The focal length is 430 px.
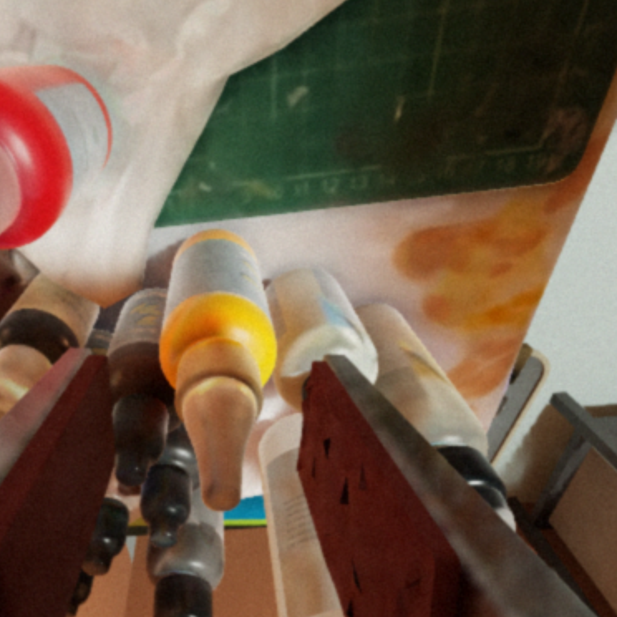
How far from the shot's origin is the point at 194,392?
0.097 m

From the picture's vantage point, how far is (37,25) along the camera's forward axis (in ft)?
0.423

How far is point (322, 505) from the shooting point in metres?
0.058

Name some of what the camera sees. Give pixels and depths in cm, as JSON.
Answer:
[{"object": "red paint bottle", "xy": [38, 125], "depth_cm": 8.7}]

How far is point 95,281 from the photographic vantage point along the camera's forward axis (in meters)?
0.149

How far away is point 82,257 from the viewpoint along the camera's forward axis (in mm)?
147

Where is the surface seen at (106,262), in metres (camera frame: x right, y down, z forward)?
(-0.076, -0.015, 0.151)

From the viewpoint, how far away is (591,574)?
1.169 m

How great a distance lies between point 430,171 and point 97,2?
0.118m

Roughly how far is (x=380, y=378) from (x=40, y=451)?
132 millimetres

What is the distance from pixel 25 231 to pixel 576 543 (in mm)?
1483

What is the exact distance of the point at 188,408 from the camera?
0.096 meters

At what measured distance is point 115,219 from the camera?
0.153 meters

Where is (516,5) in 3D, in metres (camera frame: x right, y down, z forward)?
(0.051, -0.080, 0.168)
